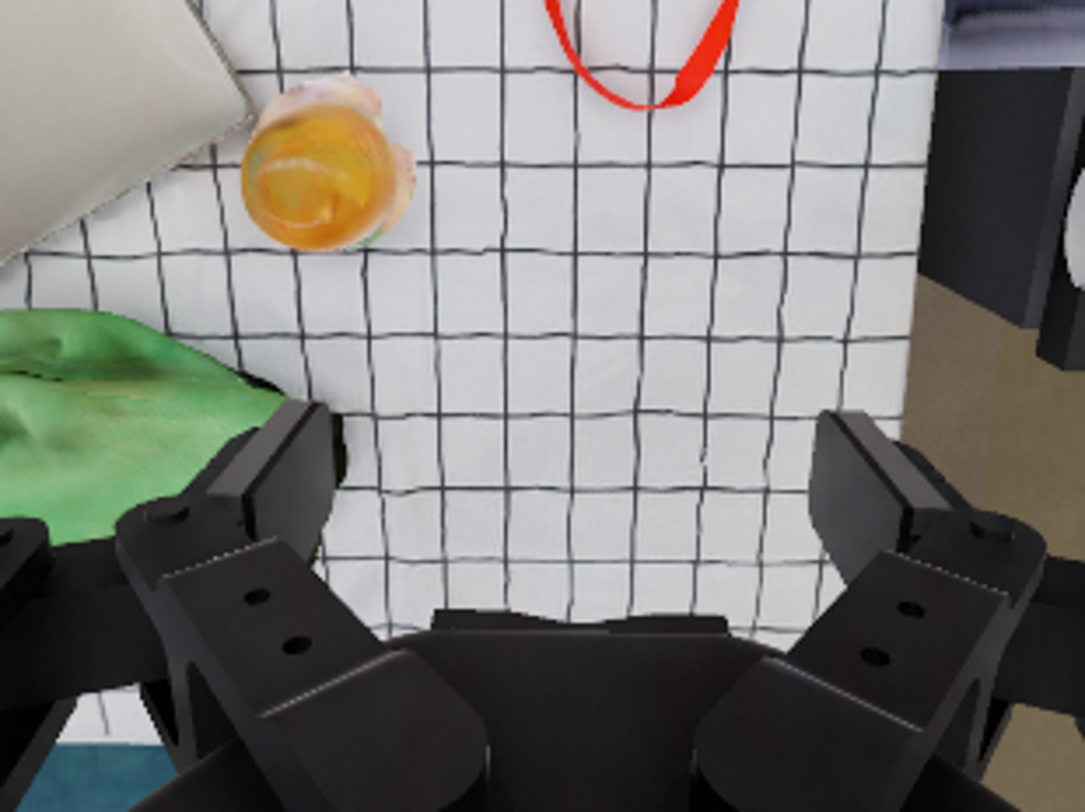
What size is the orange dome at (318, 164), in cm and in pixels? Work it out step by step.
Actual span ≈ 8.6 cm
Edges: (280, 98), (366, 244)
Span in pixels = sqrt((366 - 280)^2 + (244 - 98)^2) = 169 px
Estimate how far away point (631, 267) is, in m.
0.451
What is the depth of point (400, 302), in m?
0.457
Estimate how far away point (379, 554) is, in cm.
50.5
